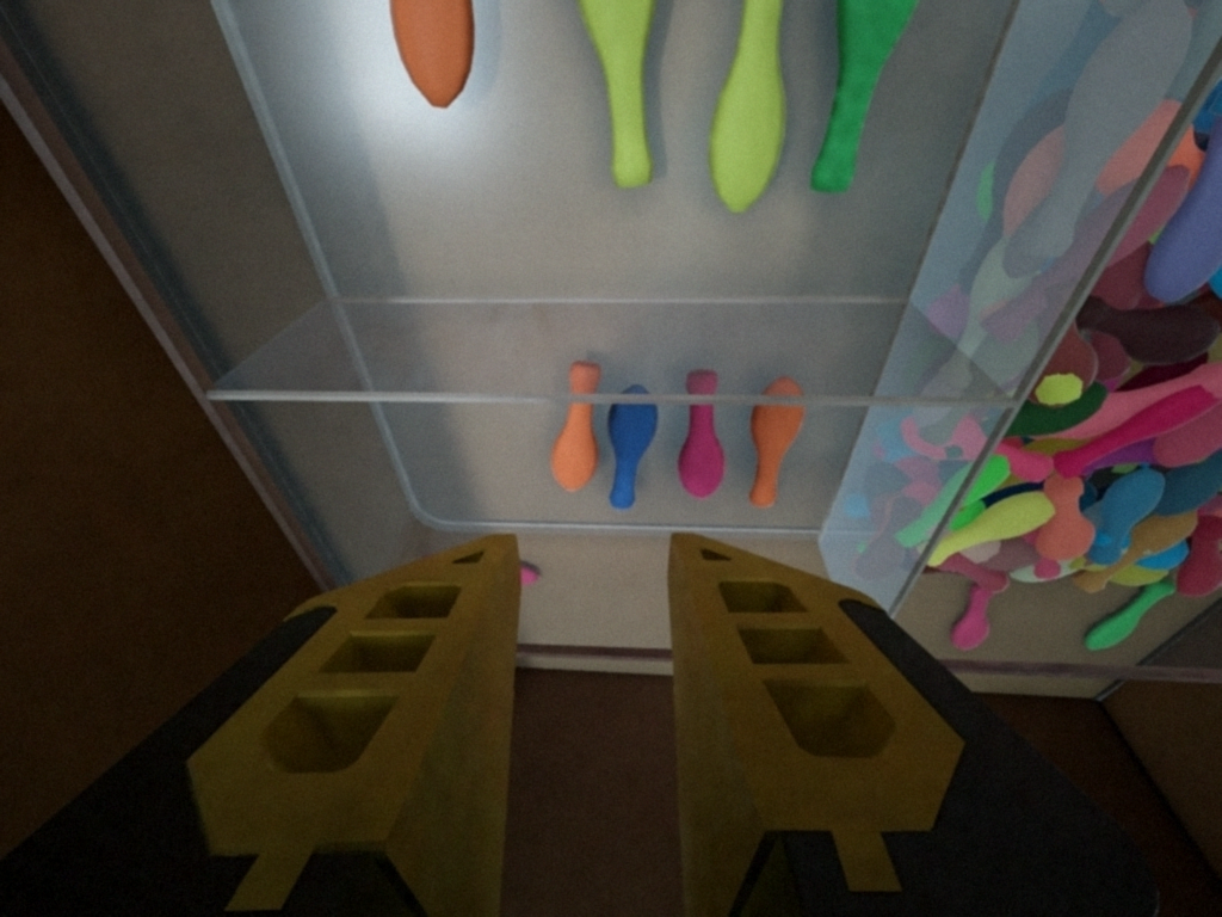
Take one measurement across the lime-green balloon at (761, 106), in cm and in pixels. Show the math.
Actual span ~ 1.4 cm
Endpoints: (717, 100), (786, 110)
Span in pixels = sqrt((786 - 717)**2 + (110 - 100)**2) = 70 px
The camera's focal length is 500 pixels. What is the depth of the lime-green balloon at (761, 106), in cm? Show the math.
Depth = focal length * actual span / span in pixels = 500 * 1.4 / 70 = 10.0 cm
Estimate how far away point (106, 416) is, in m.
0.12
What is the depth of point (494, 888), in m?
0.07
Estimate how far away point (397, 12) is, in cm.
9.1
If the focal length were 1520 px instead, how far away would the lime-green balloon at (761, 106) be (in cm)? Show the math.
Depth = focal length * actual span / span in pixels = 1520 * 1.4 / 70 = 30.4 cm
